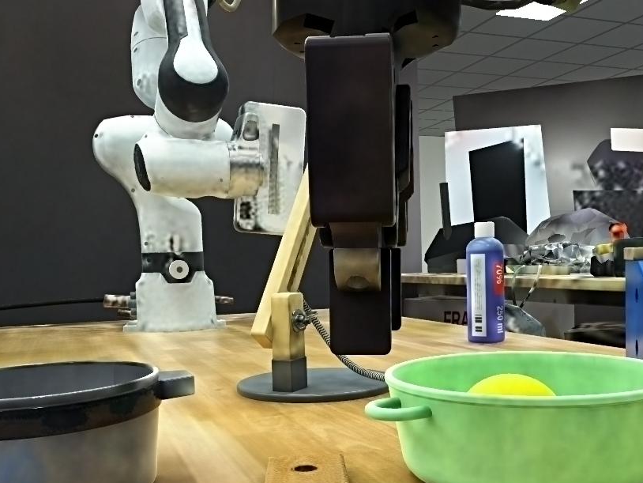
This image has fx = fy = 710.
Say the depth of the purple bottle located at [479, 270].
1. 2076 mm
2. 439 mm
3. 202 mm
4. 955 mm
4. 955 mm

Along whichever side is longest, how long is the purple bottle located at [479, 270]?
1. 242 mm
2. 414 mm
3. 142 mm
3. 142 mm

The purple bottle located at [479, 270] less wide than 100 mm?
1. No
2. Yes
2. Yes

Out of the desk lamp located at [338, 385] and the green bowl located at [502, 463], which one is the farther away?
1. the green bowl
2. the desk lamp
2. the desk lamp

